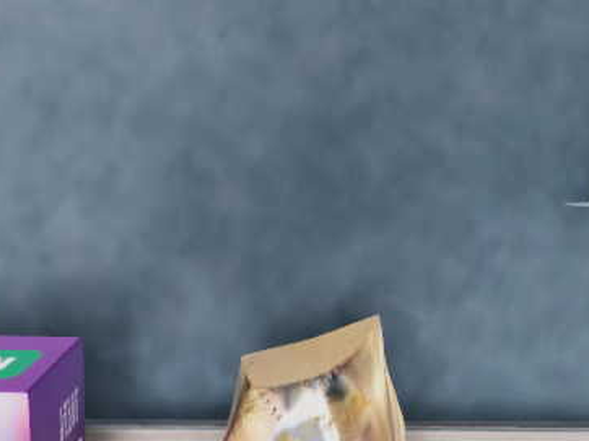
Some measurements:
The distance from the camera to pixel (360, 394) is 15.7 centimeters.
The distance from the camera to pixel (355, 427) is 15.3 centimeters.
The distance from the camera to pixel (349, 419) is 15.4 centimeters.
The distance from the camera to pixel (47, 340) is 17.6 centimeters.
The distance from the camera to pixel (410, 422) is 18.9 centimeters.
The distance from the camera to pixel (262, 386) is 15.5 centimeters.
